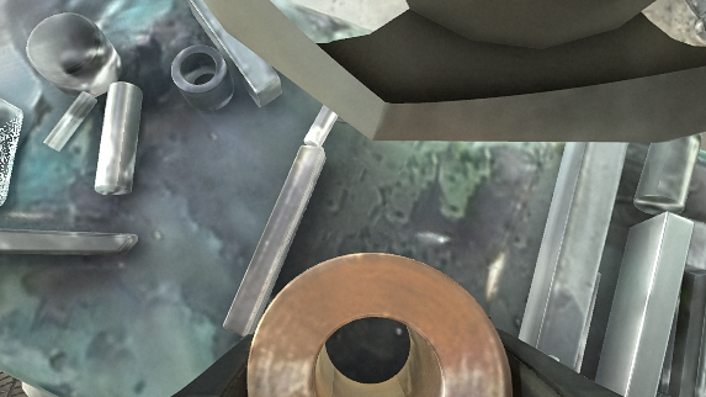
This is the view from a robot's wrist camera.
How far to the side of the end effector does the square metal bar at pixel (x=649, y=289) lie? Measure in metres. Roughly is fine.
0.08 metres right
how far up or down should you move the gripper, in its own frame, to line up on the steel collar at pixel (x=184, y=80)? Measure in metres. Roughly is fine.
0.06 metres up
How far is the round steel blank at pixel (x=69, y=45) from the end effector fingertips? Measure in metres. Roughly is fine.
0.14 metres
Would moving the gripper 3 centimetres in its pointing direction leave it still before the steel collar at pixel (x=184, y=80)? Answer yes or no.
yes
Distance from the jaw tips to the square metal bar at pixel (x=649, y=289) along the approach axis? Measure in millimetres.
21 millimetres
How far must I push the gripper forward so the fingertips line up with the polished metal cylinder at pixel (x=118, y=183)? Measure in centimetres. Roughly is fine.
5 centimetres
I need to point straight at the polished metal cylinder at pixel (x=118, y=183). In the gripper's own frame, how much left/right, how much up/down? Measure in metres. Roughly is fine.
0.08 metres left, then 0.03 metres up
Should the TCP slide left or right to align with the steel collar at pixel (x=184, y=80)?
left
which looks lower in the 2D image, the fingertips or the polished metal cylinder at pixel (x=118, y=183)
the fingertips
